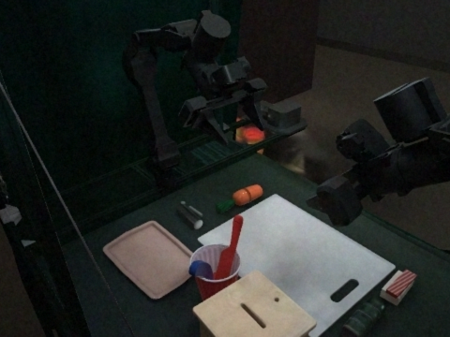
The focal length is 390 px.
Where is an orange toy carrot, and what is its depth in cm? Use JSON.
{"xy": [256, 192], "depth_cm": 107.7}
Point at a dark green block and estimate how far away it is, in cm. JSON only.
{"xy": [357, 320], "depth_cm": 71.8}
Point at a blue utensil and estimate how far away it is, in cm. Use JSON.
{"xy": [204, 271], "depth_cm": 71.5}
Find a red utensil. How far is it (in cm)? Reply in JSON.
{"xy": [225, 254], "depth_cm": 78.5}
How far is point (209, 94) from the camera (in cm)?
74.6
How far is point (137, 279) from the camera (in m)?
0.863
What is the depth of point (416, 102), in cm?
46.1
